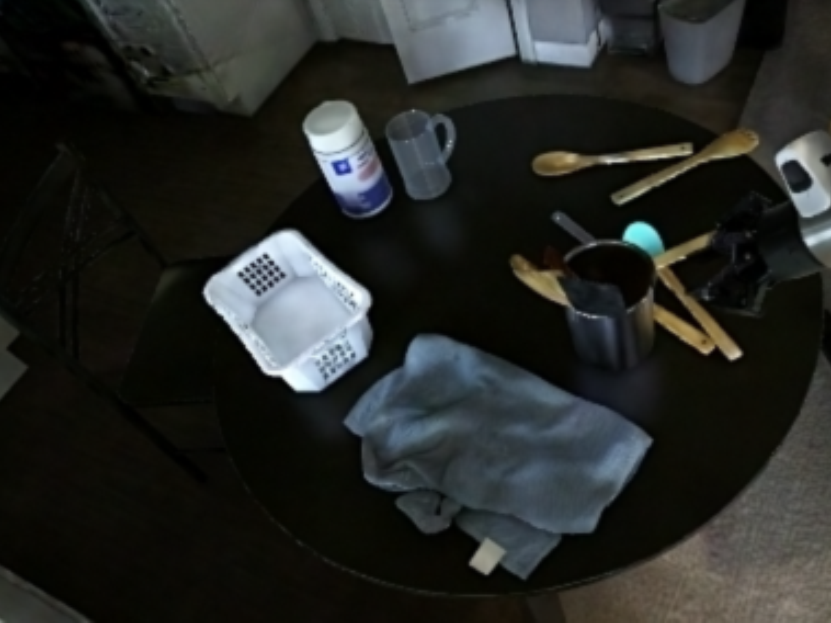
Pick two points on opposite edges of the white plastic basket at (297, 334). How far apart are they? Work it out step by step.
Actual size ≈ 19.9 cm
Opposite edges: (247, 349), (343, 272)
Apparent size = √((343 − 247)² + (349 − 272)²) = 123 px
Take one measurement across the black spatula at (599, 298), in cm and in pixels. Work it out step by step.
Actual size ≈ 8.0 cm
Opposite edges: (563, 293), (624, 303)
Apparent size = √((624 − 563)² + (303 − 293)²) = 62 px
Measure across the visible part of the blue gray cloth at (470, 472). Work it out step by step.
Actual size ≈ 28.6 cm
Opposite edges: (428, 532), (539, 377)
Apparent size = √((539 − 428)² + (532 − 377)²) = 191 px
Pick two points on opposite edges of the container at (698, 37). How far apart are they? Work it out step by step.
Actual size ≈ 25.4 cm
Opposite edges: (664, 37), (736, 37)
Apparent size = 736 − 664 = 72 px
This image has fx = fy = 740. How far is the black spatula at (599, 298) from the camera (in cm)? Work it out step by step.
Distance from the camera = focal length × actual size / apparent size = 740 × 8.0 / 62 = 95.5 cm
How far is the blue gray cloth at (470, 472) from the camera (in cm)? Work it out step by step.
Distance from the camera = focal length × actual size / apparent size = 740 × 28.6 / 191 = 110.8 cm
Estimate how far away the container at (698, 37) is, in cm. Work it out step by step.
Distance from the camera = focal length × actual size / apparent size = 740 × 25.4 / 72 = 261.1 cm
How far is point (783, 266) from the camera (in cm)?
72.2
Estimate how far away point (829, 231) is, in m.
0.659
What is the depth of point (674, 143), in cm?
142.8
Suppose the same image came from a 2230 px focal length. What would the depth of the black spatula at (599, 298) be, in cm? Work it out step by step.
Distance from the camera = focal length × actual size / apparent size = 2230 × 8.0 / 62 = 287.7 cm
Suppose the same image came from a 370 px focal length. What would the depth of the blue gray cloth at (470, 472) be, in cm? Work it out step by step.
Distance from the camera = focal length × actual size / apparent size = 370 × 28.6 / 191 = 55.4 cm
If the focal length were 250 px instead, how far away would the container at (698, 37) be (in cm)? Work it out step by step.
Distance from the camera = focal length × actual size / apparent size = 250 × 25.4 / 72 = 88.2 cm
